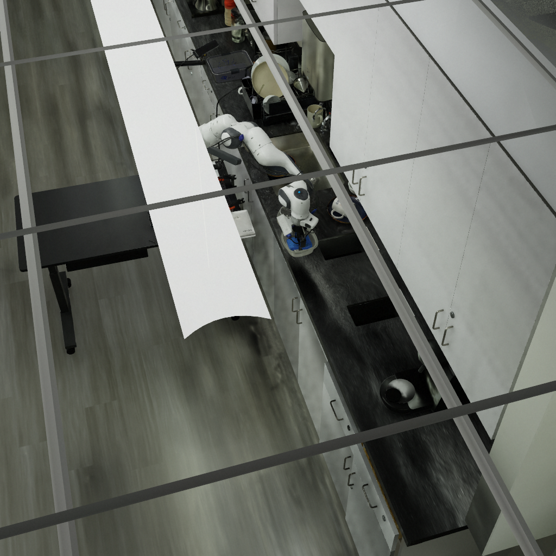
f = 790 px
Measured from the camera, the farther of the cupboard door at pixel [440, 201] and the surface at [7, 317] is the surface at [7, 317].
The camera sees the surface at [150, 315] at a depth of 4.81 m.
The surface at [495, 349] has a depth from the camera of 2.53 m.
